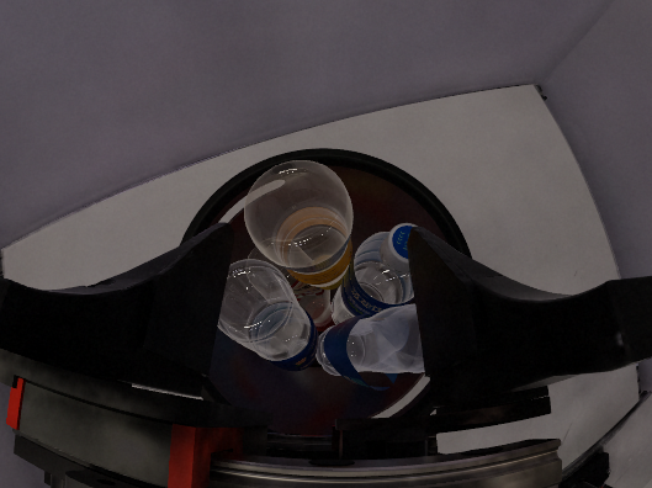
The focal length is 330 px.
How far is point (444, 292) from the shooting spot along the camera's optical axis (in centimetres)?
10.2

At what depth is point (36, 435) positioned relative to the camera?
0.087ft

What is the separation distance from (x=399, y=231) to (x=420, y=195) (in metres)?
0.028

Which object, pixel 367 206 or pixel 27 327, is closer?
pixel 27 327

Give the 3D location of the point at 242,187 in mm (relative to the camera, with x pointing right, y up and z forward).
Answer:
(-55, 37, 213)

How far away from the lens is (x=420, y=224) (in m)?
0.244

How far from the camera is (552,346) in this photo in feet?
0.161

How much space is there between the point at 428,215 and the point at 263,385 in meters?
0.196

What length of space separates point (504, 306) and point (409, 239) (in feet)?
0.263

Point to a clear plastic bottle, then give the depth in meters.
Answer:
(282, 199), 0.201 meters

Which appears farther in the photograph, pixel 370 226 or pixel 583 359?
pixel 370 226

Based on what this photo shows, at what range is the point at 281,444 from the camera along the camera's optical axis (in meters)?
0.098

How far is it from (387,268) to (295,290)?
0.387ft

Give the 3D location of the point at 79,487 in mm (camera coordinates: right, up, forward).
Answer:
(-27, -28, 23)

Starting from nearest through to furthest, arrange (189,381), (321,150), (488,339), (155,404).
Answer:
(155,404) → (488,339) → (189,381) → (321,150)

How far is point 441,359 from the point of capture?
0.104m

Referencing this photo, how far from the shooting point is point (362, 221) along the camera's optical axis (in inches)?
12.34

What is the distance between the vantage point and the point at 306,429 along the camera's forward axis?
20.7 cm
